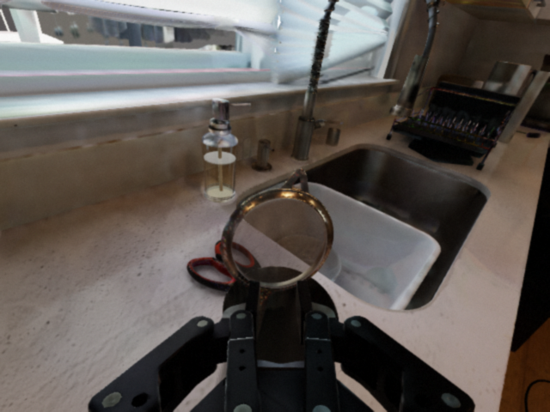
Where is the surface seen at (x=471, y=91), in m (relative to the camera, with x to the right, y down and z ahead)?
(0.781, -0.456, 1.141)

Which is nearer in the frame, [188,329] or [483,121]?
[188,329]

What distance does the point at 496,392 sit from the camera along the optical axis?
318 mm

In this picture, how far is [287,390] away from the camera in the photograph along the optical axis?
0.106 metres

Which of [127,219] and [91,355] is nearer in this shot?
[91,355]

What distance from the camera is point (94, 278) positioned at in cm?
38.1

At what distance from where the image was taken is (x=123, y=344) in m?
0.312

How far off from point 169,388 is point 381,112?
1392 mm

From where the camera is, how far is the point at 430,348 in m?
0.355

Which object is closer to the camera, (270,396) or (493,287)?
(270,396)

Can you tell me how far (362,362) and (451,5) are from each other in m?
1.856

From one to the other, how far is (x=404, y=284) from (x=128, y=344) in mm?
585

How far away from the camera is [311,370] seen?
10.8 centimetres

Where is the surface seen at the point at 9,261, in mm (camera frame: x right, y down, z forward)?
(-359, 75, 388)

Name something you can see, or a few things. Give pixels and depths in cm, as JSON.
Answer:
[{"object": "clear soap dispenser", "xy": [223, 154], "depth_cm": 51.1}, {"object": "small round strainer", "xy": [300, 233], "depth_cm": 17.7}, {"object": "dish rack", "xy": [486, 114], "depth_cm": 113.4}]

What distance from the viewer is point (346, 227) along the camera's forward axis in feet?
2.452

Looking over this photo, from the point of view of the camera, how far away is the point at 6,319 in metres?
0.320

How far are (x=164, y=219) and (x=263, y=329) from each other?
31.8 cm
